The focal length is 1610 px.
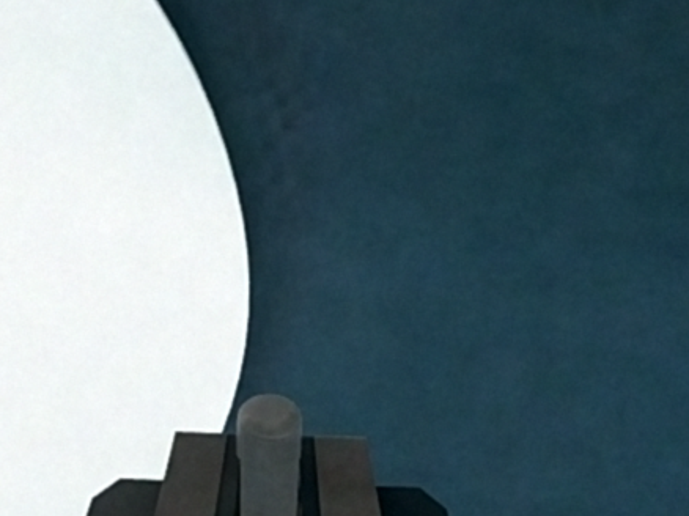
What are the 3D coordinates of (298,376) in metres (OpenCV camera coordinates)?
(-0.008, 0.021, 0.284)

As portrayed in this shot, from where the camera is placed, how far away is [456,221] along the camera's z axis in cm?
26.4

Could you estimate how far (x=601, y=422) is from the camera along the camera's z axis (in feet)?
0.956

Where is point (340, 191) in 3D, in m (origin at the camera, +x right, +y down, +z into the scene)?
(-0.001, -0.011, 0.260)

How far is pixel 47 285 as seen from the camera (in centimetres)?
26.4

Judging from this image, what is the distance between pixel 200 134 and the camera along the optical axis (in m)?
0.232

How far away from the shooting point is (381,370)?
0.929 ft

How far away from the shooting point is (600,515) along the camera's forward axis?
1.002 feet

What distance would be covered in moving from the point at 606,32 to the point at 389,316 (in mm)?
63

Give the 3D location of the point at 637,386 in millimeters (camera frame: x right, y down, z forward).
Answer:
(51, 23, 286)

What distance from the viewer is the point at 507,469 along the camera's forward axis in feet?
0.978

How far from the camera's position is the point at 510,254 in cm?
26.9

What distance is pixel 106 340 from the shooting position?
0.266 meters
